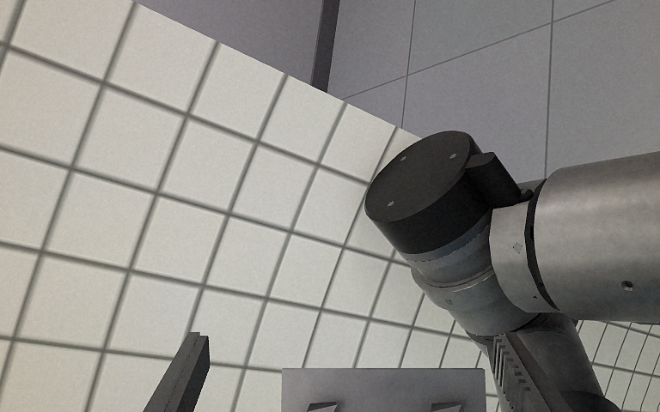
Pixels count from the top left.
**Question:** How far back from the lens is the point at (629, 51)? Measure in centimeters.
**Answer:** ~167 centimeters

**Question:** Judging from the image, how far is the point at (546, 130) from the point at (555, 23)? Measure in centimeters.
**Answer:** ~35 centimeters

**Question:** Tell me the distance between the camera and the point at (554, 141). Measure in centimeters.
**Answer:** ~177 centimeters

**Question:** Which is nearer in depth, the point at (467, 378) or the point at (546, 130)?
**Answer:** the point at (467, 378)

**Question:** What is the Euclidean distance between the point at (554, 141) and the point at (546, 65)? Measure in centimeters.
**Answer:** ~25 centimeters

**Question:** Checking: how far is the point at (555, 23) from my camera right now? Measure in centimeters.
**Answer:** ~188 centimeters

**Question:** If I'm looking through this camera, how far away is the point at (623, 131)? Measure in centimeters.
**Answer:** ~162 centimeters

**Question:** Does the gap between the lens and the point at (546, 65) exceed 500 centimeters?
**Answer:** no

